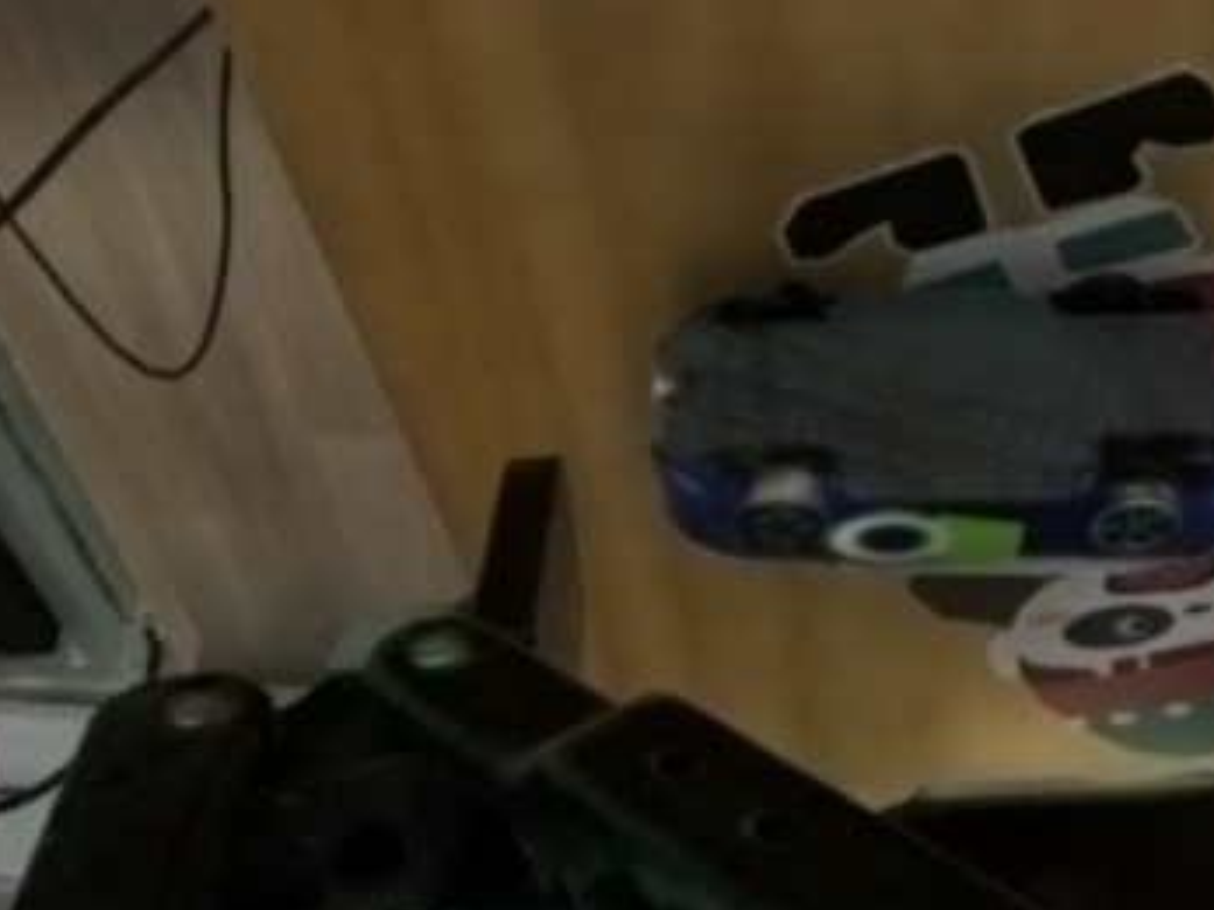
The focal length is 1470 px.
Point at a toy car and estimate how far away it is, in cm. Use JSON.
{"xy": [1044, 404], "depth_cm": 16.3}
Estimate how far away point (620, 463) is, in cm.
20.9
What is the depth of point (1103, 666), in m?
0.25
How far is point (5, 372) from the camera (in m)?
0.53
